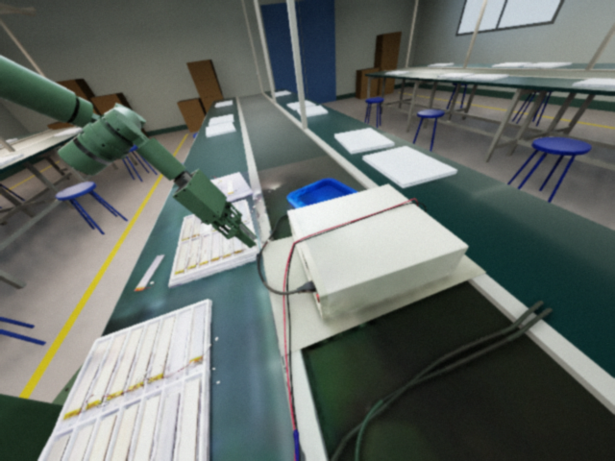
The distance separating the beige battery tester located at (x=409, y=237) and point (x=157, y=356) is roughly five hundred seventy-one millimetres.
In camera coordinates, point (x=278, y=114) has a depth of two thousand one hundred two millimetres.
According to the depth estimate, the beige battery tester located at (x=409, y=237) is four hundred thirty-seven millimetres from the camera.
